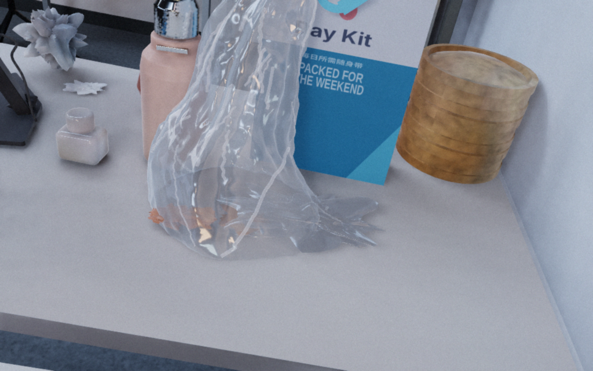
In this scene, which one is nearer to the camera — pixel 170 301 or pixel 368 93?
pixel 170 301

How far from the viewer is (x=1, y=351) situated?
1204 mm

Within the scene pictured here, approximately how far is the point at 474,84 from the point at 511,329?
0.302m

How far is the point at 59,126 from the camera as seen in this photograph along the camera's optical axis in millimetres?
689

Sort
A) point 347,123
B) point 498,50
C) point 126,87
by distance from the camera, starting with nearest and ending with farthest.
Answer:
point 347,123
point 126,87
point 498,50

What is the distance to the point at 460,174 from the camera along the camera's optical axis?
70.7 centimetres

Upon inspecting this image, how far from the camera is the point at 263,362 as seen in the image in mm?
437

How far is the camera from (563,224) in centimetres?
56.8

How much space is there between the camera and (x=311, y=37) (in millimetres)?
589

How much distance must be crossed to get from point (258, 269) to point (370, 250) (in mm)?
133

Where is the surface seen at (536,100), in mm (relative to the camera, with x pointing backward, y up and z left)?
(-699, 118, -332)

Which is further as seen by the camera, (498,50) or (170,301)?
(498,50)

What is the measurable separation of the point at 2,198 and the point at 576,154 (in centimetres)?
63.8

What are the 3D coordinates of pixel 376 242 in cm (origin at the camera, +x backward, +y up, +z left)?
(-58.1, -6.6, -9.2)

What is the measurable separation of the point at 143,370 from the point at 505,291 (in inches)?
37.65

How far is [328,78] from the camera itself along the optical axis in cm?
61.3

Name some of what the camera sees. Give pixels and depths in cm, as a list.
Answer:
- clear bag [253,65]: 52.4 cm
- spiky grey-white ornament [56,36]: 76.1 cm
- small jar [84,134]: 60.7 cm

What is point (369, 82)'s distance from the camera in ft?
1.994
